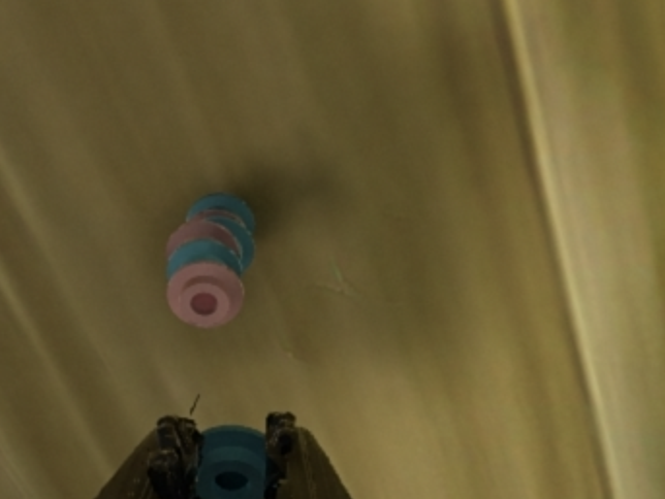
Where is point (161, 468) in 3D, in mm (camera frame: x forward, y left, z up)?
(75, 15, -18)

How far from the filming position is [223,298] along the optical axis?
0.431 ft

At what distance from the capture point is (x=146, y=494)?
7.5 centimetres

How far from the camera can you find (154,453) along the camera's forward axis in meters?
0.077

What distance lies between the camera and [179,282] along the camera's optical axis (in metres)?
0.132

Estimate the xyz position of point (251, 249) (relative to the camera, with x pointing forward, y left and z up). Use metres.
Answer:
(0.143, 0.014, 0.000)

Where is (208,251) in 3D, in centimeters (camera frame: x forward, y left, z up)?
(13.4, 1.9, 0.0)

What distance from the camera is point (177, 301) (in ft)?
0.438

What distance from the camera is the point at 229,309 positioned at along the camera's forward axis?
0.442 ft

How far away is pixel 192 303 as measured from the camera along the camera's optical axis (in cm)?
13.3

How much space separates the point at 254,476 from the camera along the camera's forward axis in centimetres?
9.5

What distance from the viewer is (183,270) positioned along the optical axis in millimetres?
131
